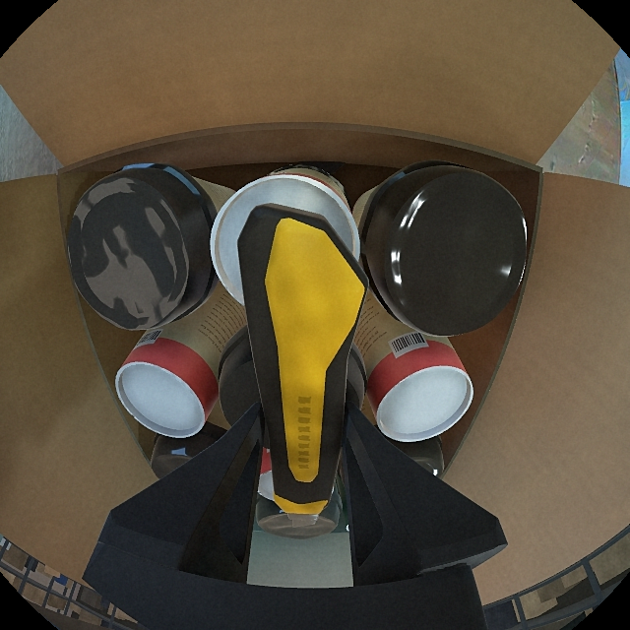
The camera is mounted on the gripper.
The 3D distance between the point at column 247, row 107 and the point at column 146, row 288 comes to 0.085m.
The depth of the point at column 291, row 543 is 0.226m.
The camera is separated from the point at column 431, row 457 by 0.158m.
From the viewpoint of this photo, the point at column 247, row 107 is 0.082m away.
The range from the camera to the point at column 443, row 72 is 0.062m.
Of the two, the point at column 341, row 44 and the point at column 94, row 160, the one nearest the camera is the point at column 341, row 44.
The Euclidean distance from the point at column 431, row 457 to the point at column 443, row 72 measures 0.204m.
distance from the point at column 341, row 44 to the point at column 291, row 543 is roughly 0.368m
